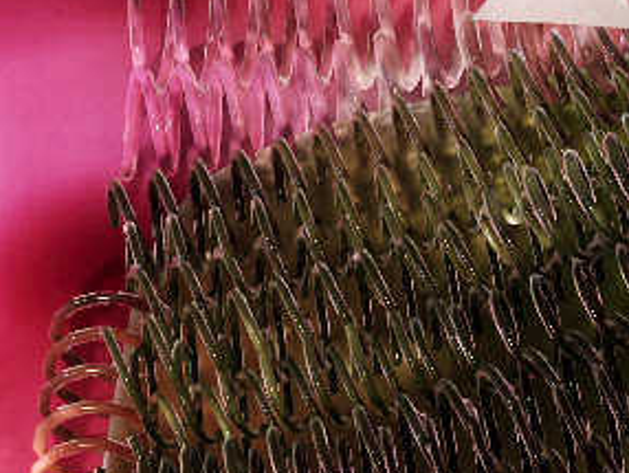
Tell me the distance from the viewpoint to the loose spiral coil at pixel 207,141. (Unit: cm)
Roughly 53.2 cm.
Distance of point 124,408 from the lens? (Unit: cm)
It's about 50.0 cm away.
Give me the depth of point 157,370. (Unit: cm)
That's 51.4 cm.
